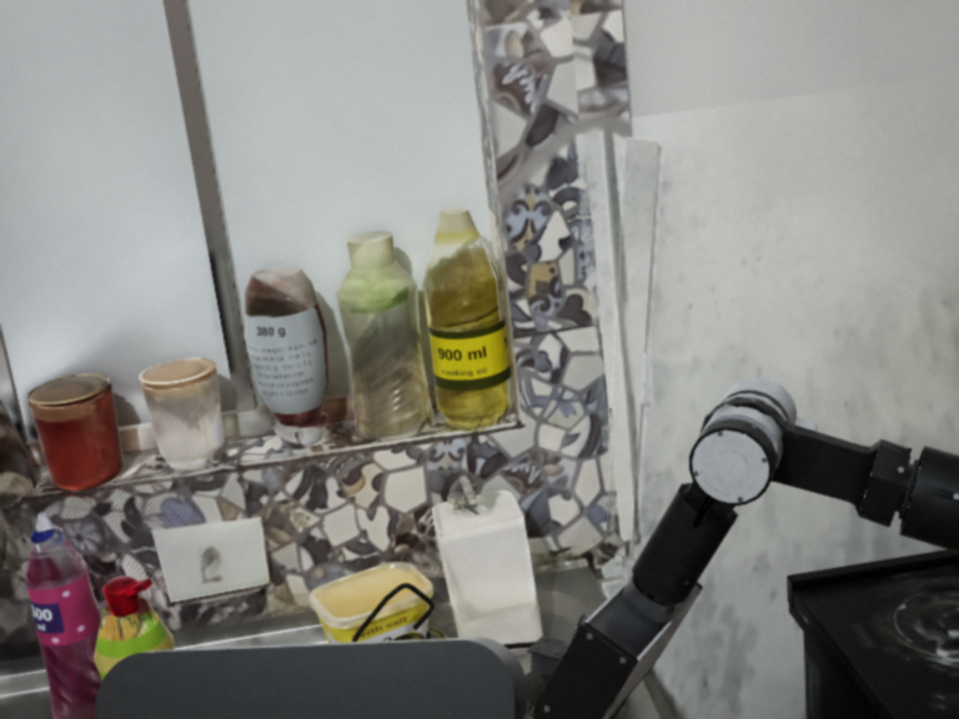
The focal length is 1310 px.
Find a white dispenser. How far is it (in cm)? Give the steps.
Pixel: (475, 543)
Edge pixels: (443, 567), (529, 553)
Apparent span = √((529 - 443)² + (567 - 553)²) = 87 px
Real span ≈ 9.1 cm
Depth = focal length · real span / apparent span = 1310 · 9.1 / 87 = 137.0 cm
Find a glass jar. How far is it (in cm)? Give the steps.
Pixel: (196, 398)
Edge pixels: (175, 359), (196, 466)
Apparent span = √((196 - 175)² + (466 - 359)²) = 109 px
Real span ≈ 11.9 cm
Depth = focal length · real span / apparent span = 1310 · 11.9 / 109 = 143.0 cm
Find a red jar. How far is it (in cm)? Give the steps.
Pixel: (90, 436)
Edge pixels: (41, 448), (119, 432)
Apparent span = √((119 - 41)² + (448 - 432)²) = 80 px
Real span ≈ 8.1 cm
Depth = focal length · real span / apparent span = 1310 · 8.1 / 80 = 132.6 cm
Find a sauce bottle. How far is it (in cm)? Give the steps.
Pixel: (275, 307)
Edge pixels: (281, 266), (293, 446)
Apparent span = √((293 - 281)² + (446 - 266)²) = 180 px
Real span ≈ 19.8 cm
Depth = focal length · real span / apparent span = 1310 · 19.8 / 180 = 144.1 cm
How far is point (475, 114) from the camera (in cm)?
142.1
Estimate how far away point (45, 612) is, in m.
1.302
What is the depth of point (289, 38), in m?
1.370
